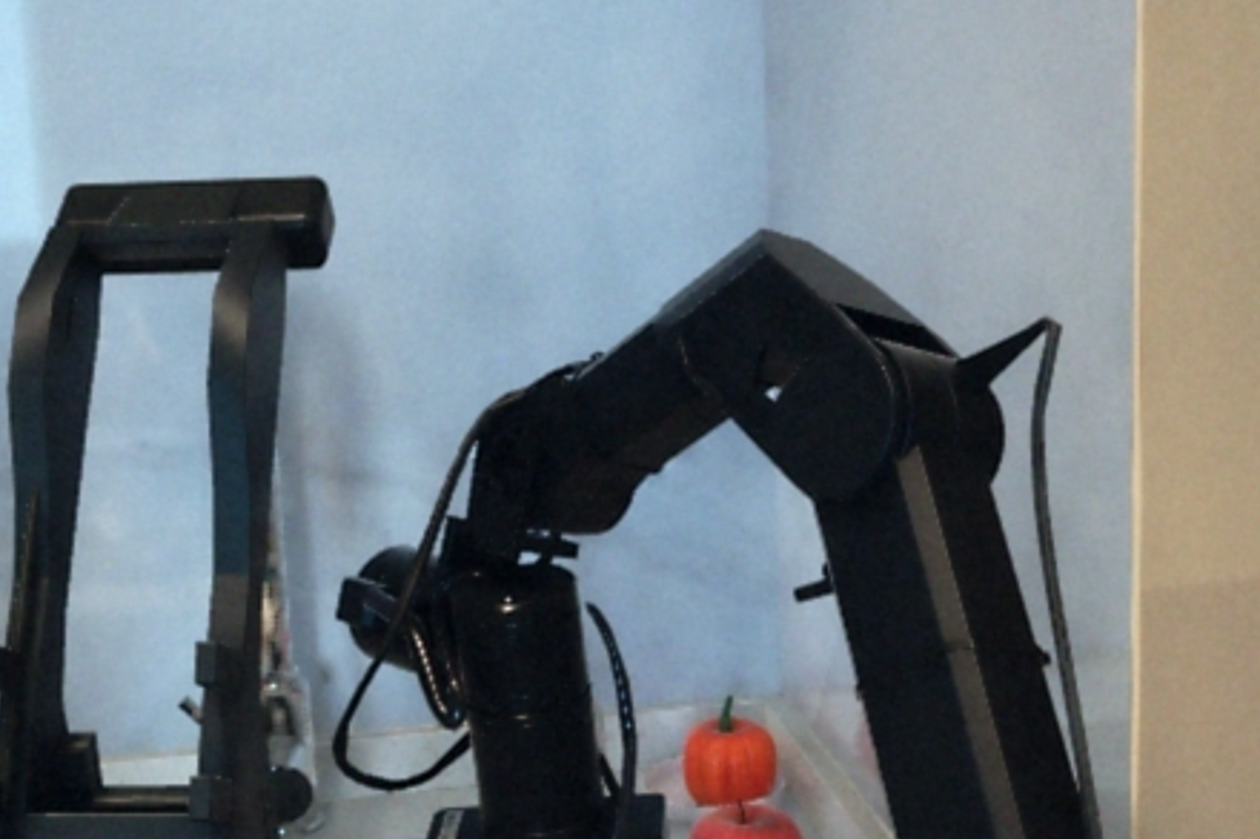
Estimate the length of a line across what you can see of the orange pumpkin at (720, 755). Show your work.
True size ≈ 6.8 cm
Endpoints: (691, 727), (763, 798)
Apparent size = √((763 - 691)² + (798 - 727)²) = 101 px
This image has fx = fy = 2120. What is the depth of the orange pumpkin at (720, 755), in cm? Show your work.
Distance = focal length · true size / apparent size = 2120 · 6.8 / 101 = 142.7 cm
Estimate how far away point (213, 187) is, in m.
0.836
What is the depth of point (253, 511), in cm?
76.3
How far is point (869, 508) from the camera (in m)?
0.770
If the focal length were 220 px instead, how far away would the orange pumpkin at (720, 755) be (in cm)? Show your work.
Distance = focal length · true size / apparent size = 220 · 6.8 / 101 = 14.8 cm
